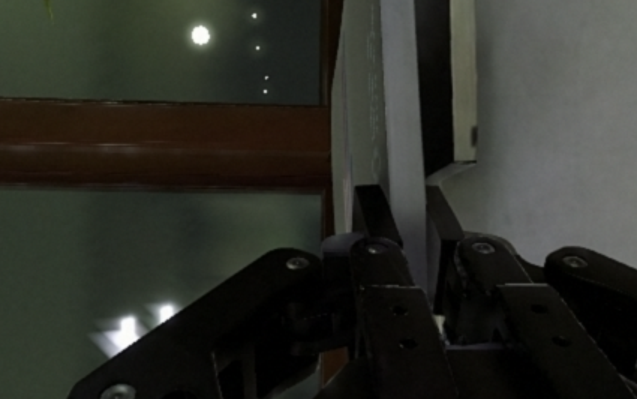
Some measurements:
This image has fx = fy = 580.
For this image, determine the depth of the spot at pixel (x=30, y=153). 0.400 m
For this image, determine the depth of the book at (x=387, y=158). 0.157 m
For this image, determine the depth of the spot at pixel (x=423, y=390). 0.080 m
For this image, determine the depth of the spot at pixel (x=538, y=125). 0.290 m
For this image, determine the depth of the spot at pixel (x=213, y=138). 0.381 m
